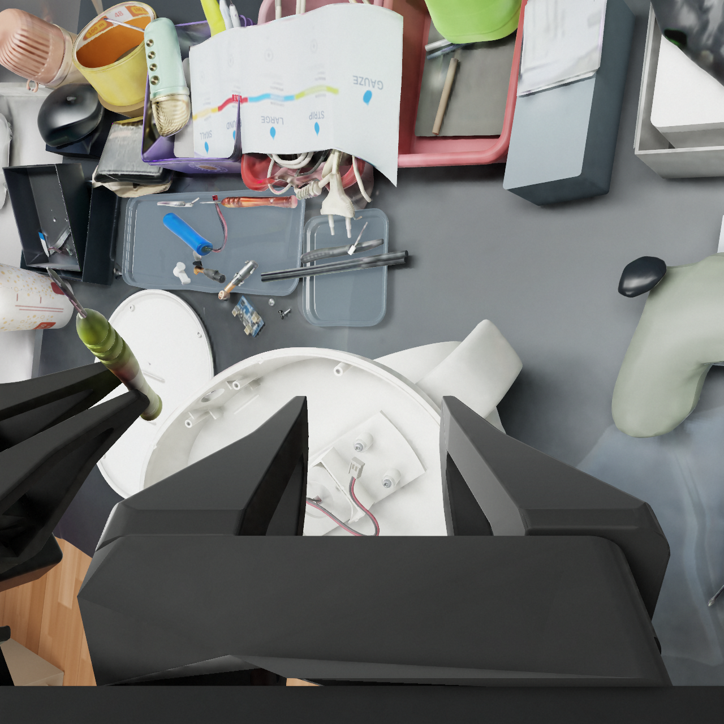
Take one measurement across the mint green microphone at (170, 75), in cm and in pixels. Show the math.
True size ≈ 3.5 cm
Opposite edges: (149, 80), (183, 73)
Size in pixels = √((183 - 149)² + (80 - 73)²) = 35 px
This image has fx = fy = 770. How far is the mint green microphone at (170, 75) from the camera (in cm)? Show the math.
Depth = focal length · true size / size in pixels = 770 · 3.5 / 35 = 77.0 cm
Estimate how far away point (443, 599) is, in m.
0.095
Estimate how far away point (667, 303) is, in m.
0.461
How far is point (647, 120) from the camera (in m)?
0.478
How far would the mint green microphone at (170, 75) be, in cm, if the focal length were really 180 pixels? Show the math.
Depth = focal length · true size / size in pixels = 180 · 3.5 / 35 = 18.0 cm
